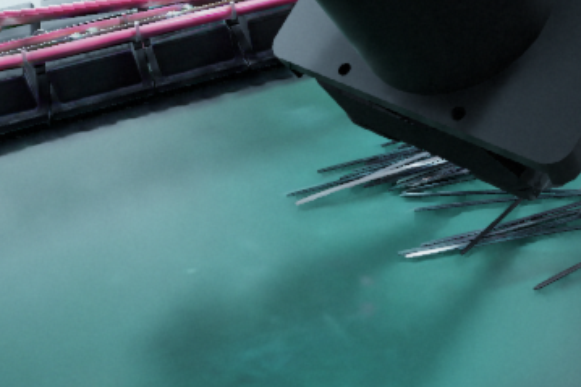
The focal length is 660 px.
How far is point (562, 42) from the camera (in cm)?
16.0
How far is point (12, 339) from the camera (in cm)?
24.9
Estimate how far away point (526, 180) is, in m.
0.178
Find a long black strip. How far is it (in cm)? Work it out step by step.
Location: (212, 52)
Edge pixels: (65, 27), (84, 119)
Span in the image = √((84 − 65)² + (119 − 27)²) = 94 px
Real span ≈ 4.8 cm
Depth = focal length × real span / span in the image = 660 × 4.8 / 94 = 33.7 cm
